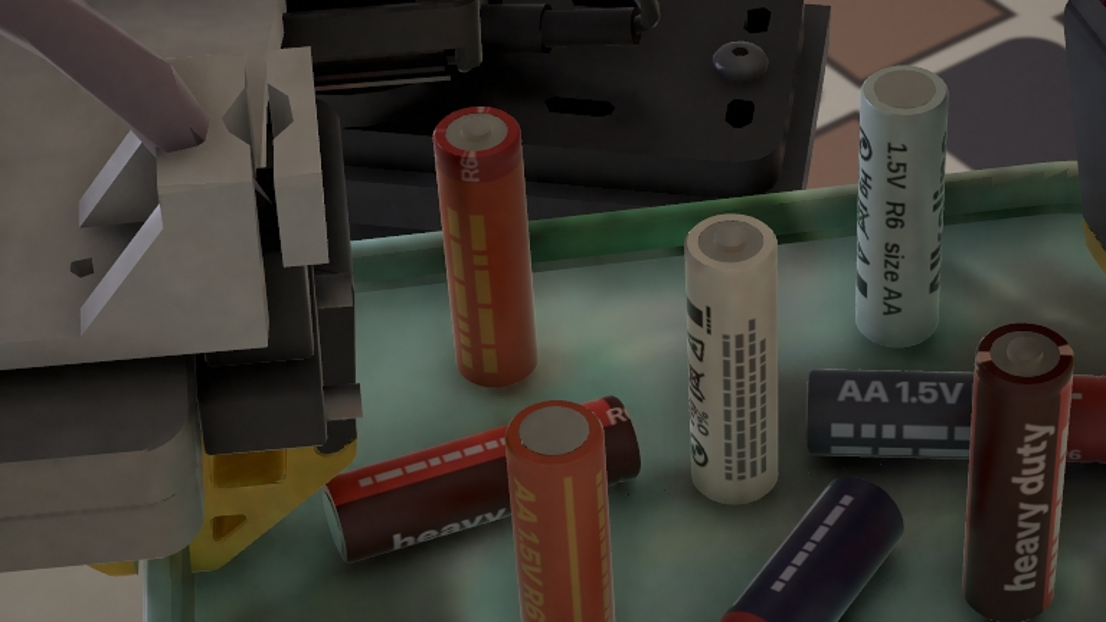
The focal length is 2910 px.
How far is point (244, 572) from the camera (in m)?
0.444
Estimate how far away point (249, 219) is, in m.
0.313
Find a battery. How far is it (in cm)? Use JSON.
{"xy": [379, 503], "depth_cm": 43.7}
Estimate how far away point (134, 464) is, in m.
0.327
